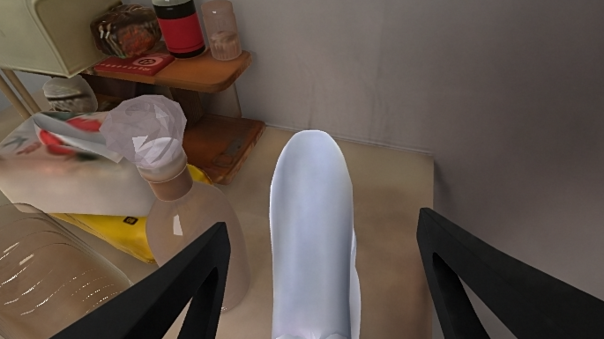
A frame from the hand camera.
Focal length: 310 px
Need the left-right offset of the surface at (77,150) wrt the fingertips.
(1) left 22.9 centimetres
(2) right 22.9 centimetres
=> 1
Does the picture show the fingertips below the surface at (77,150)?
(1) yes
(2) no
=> 1
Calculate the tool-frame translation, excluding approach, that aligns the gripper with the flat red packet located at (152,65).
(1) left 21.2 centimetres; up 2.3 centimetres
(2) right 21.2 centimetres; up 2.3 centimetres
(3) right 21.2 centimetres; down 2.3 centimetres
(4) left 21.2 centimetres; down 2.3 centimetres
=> 4
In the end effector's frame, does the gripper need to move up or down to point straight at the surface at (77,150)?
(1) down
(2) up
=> 1
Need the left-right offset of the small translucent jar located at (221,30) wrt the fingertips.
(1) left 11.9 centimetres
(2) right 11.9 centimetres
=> 1
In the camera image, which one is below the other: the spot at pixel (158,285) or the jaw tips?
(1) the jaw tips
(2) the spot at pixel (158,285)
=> 2
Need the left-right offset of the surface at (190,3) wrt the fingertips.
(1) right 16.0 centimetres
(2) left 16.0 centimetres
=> 2
